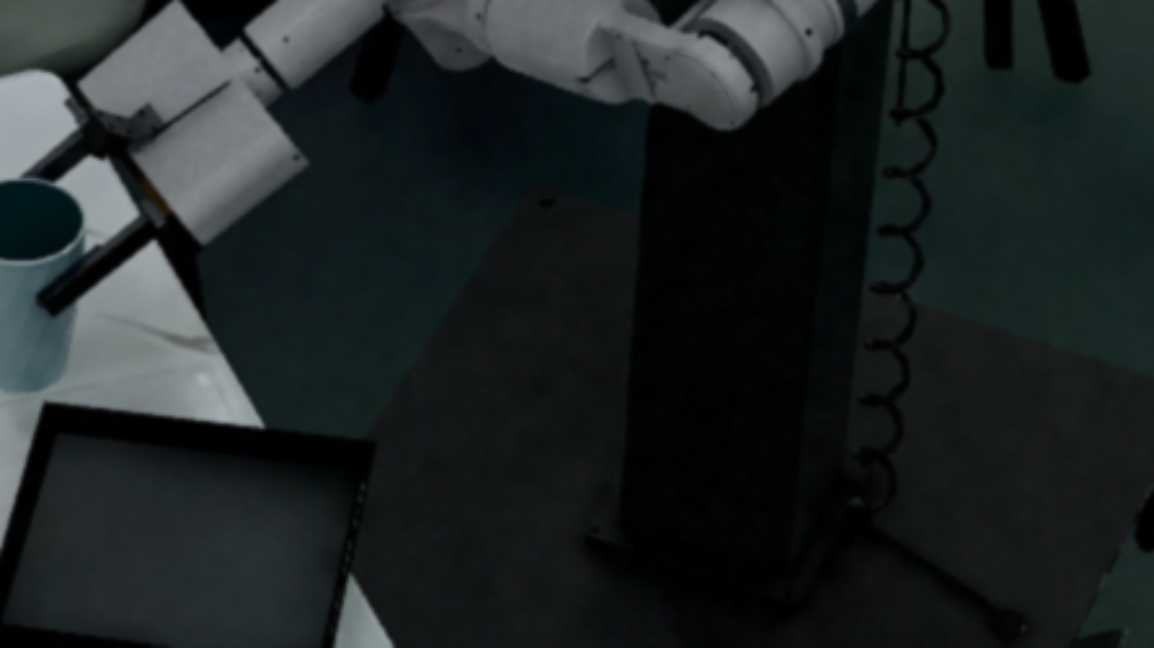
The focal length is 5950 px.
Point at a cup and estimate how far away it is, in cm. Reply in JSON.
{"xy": [40, 233], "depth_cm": 391.2}
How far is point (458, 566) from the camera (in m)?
4.514
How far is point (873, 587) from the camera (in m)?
4.508
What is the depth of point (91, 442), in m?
3.943
